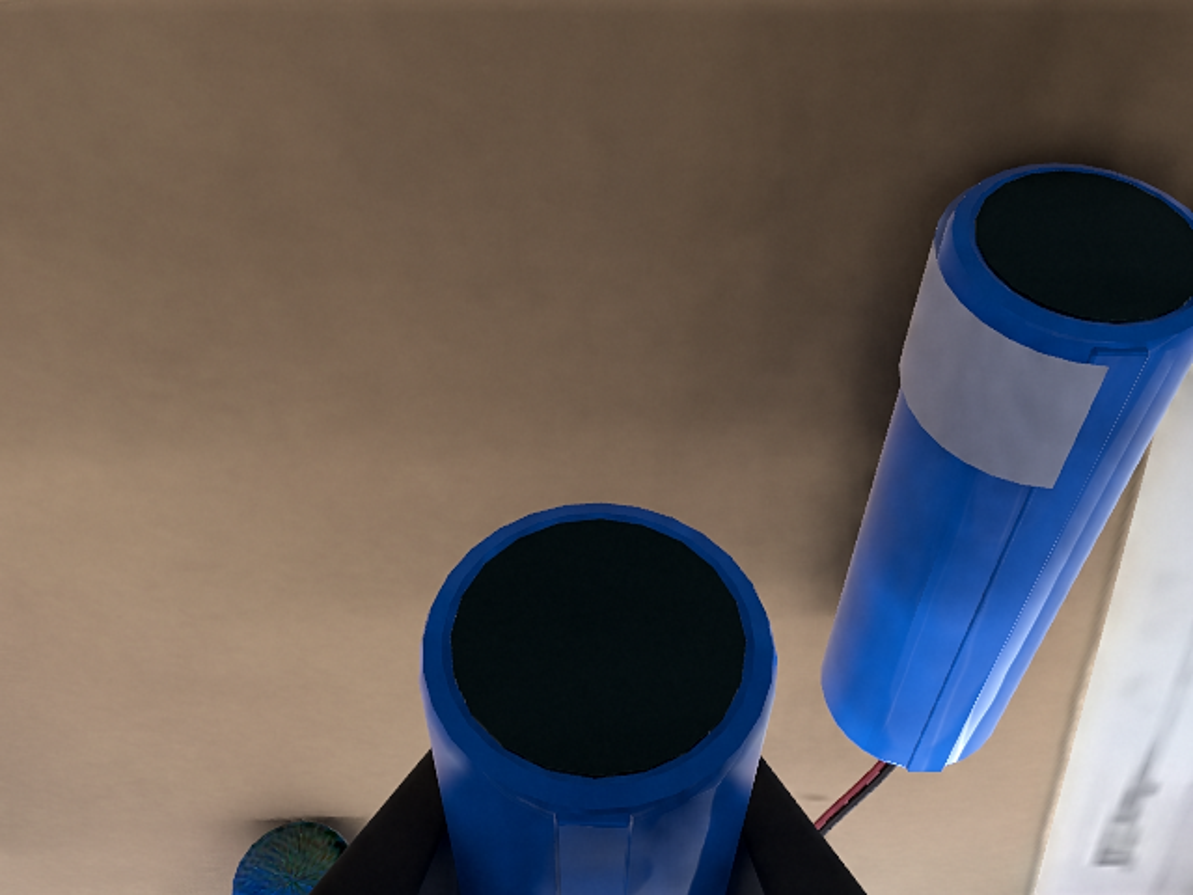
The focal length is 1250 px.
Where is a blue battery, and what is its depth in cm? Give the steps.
Position in the image: (629, 631)
Edges: (421, 699), (773, 699)
Apparent size = 773 - 421 = 352 px
Real size ~ 2.1 cm
Depth = focal length * real size / apparent size = 1250 * 2.1 / 352 = 7.5 cm
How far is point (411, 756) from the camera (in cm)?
20.2
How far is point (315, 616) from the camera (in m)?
0.169
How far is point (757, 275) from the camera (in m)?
0.119
